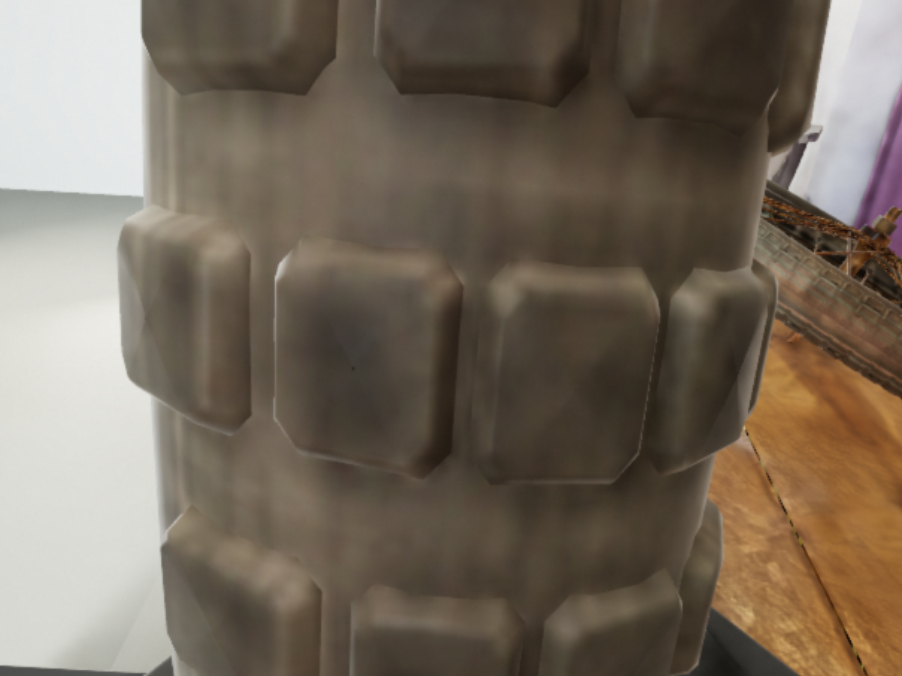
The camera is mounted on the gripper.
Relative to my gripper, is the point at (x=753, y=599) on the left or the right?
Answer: right
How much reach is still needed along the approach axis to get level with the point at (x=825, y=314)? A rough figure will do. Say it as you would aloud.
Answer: thirty-six centimetres
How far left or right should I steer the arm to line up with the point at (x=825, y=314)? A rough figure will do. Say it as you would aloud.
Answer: twenty-three centimetres to the right
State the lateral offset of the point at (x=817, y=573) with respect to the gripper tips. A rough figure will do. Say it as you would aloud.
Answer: twenty-two centimetres to the right
